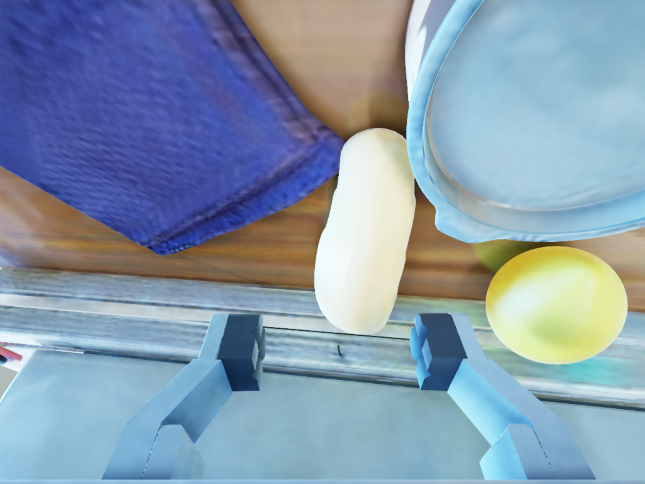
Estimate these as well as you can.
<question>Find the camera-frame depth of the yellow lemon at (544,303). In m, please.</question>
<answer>0.104</answer>
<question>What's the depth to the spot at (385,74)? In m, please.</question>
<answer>0.083</answer>
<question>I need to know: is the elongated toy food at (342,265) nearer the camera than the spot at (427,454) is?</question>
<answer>yes</answer>
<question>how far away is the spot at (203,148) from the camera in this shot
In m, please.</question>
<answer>0.095</answer>
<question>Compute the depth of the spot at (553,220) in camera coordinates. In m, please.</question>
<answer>0.077</answer>
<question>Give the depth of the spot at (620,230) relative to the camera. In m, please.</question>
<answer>0.071</answer>
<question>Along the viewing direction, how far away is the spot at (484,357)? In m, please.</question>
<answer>0.088</answer>
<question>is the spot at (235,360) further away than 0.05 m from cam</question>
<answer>yes</answer>
